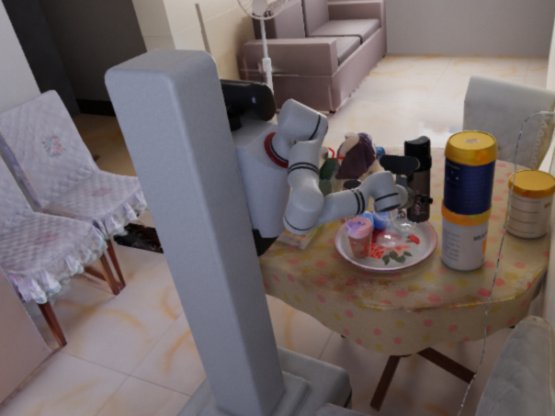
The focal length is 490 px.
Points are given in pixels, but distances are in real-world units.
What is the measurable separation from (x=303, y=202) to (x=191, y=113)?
0.298m

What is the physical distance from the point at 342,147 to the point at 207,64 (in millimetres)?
797

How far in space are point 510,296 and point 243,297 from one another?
0.714 m

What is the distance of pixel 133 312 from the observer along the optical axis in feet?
8.571

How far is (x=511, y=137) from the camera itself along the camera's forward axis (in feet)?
6.485

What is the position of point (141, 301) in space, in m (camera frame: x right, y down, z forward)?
(-0.737, 0.508, 2.679)

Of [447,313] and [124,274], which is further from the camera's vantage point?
[124,274]

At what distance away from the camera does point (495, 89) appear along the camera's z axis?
199.2cm

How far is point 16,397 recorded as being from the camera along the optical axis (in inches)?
88.67

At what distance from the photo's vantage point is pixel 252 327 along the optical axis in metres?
1.372

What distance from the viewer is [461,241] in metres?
1.324

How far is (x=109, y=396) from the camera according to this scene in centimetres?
217.3

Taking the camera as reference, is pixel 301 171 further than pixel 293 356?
No

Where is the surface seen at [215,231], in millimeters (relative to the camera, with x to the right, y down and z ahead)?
(-145, 56, 1150)

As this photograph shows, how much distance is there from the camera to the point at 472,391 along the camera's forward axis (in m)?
1.901

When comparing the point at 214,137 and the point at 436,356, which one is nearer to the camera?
the point at 214,137

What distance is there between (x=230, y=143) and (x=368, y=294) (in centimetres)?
58.1
